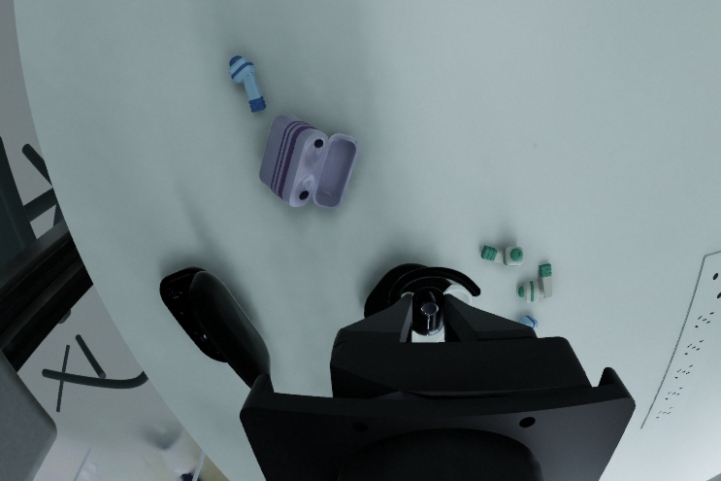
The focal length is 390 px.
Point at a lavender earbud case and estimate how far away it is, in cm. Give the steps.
Location: (326, 169)
Endpoints: (264, 151), (349, 179)
Span in the image = √((349 - 264)² + (179 - 151)²) = 89 px
Physical span ≈ 5.5 cm
Distance = focal length · physical span / span in the image = 390 · 5.5 / 89 = 24.1 cm
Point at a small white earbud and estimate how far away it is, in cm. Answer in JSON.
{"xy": [545, 290], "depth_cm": 28.3}
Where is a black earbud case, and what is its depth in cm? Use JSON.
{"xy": [216, 310], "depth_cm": 21.9}
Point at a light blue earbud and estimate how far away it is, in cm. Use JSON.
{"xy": [243, 66], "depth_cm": 20.5}
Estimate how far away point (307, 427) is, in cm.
8.3
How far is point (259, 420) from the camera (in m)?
0.082
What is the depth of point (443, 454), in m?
0.075
